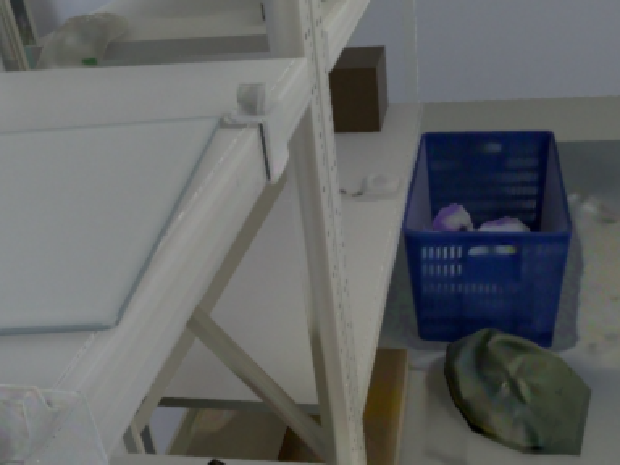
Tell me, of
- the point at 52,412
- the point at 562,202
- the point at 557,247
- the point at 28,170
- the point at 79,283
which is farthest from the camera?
the point at 562,202

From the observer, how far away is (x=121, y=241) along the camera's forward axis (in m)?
0.434

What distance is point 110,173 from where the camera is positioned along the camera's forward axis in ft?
1.733

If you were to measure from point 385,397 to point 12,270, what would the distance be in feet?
3.888

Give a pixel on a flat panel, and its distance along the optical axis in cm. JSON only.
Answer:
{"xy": [15, 210], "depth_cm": 48.9}

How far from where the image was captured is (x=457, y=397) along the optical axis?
4.998ft

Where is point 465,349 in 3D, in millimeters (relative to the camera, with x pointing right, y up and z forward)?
(340, -255, 1570)

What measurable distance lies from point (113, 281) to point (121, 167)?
0.165 m

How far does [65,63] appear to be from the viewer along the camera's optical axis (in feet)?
2.928

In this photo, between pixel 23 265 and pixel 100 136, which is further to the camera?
pixel 100 136

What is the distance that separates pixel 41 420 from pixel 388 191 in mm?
1557

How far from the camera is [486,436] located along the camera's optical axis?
1.462 m

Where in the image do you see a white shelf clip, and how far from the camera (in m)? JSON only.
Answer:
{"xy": [272, 136], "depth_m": 0.606}

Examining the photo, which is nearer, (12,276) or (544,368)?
(12,276)

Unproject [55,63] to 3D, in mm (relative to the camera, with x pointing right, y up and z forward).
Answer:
(-309, 205, 896)

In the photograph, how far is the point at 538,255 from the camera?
153.9cm

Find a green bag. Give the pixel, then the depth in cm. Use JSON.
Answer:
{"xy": [498, 388], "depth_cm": 146.4}

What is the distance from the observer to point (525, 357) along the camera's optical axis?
5.094 feet

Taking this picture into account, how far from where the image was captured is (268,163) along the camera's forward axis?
0.612m
